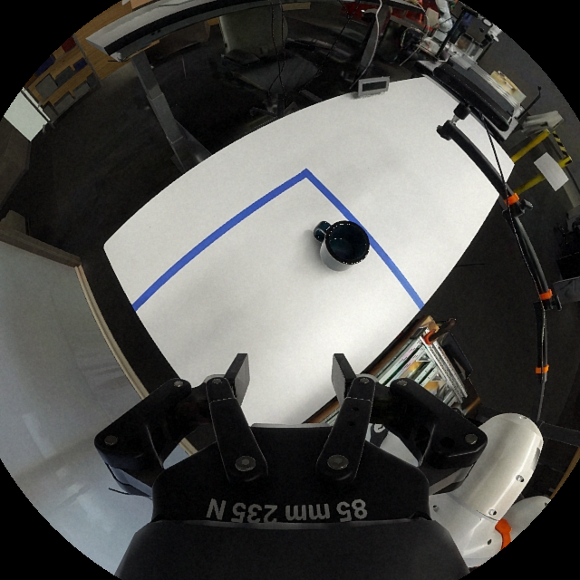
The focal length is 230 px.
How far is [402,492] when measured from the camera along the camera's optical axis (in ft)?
0.133

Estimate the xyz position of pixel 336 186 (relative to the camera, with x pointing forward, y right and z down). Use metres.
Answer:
(0.617, 0.136, -0.302)

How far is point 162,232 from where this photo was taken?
568mm

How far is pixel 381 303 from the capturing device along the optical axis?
0.570 metres

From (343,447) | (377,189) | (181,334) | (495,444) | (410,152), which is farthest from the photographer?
(410,152)

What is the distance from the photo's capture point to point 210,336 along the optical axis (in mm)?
534

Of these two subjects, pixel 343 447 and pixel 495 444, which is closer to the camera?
pixel 343 447

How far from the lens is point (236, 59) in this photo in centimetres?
77.5

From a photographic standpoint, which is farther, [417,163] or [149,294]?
[417,163]

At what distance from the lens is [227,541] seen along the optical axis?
0.016m

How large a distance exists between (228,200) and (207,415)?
1.959 ft

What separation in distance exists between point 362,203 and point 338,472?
2.196 feet

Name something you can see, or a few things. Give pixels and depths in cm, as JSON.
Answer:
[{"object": "mug", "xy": [349, 239], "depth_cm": 56.5}]

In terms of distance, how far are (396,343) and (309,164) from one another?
23.21 inches

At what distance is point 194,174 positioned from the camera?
60.1 cm

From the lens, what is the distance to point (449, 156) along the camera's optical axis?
2.245 feet

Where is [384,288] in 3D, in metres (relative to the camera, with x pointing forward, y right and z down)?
(0.576, 0.250, -0.004)

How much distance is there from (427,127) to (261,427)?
1.161 meters
